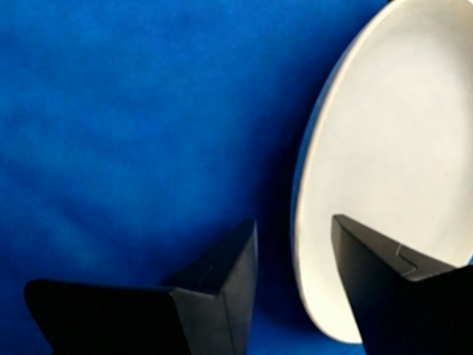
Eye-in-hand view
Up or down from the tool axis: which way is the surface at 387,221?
down
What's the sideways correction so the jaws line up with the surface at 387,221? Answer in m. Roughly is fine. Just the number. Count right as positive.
0.06
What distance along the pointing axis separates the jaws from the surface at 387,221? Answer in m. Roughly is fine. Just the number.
0.05
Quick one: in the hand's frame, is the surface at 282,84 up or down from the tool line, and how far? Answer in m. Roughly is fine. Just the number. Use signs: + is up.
0.05
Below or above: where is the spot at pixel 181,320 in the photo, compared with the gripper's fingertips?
below
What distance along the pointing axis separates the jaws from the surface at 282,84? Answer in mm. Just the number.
21
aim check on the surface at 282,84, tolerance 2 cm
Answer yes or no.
no
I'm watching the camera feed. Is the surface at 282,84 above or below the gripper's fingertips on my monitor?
above
